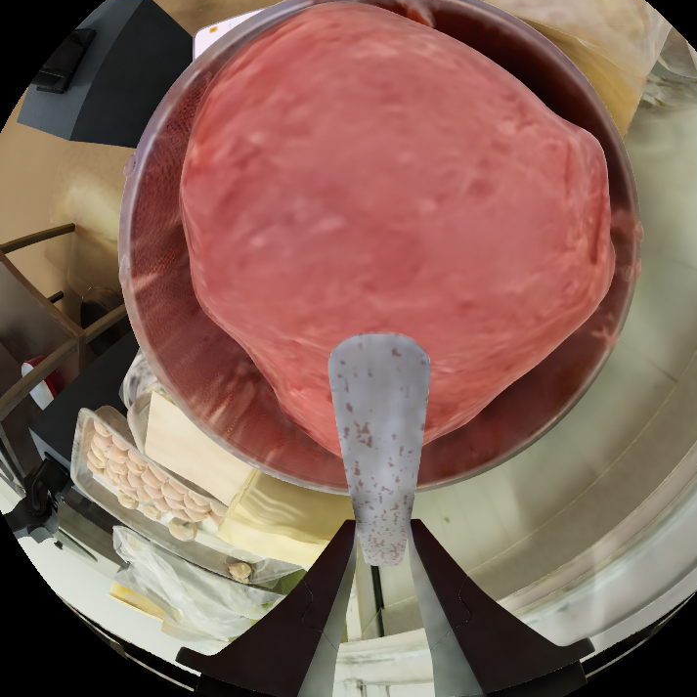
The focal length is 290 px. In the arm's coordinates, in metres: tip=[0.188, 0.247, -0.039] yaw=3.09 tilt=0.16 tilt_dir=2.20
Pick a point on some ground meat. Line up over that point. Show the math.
Ground meat: at (410, 129)
Going straight down, the gripper lands at: (373, 437)
Error right in the picture ≈ 0.006 m
Error up in the picture ≈ 0.128 m
Picture right, in the arm's axes = (cos(yaw), sin(yaw)) = (cos(3.09), sin(3.09)) = (-0.999, 0.052)
Picture up, in the arm's axes = (-sin(yaw), cos(yaw)) = (-0.052, -0.999)
Move = error right × picture right + error up × picture up = 0.006 × (-0.999, 0.052) + 0.128 × (-0.052, -0.999) = (-0.013, -0.128) m
Goal = tip + move = (0.188, 0.247) + (-0.013, -0.128) = (0.175, 0.119) m
Length of the move = √((-0.013)² + (-0.128)²) = 0.129 m
Already lined up (within 0.02 m)? 0.129 ≥ 0.02, so no
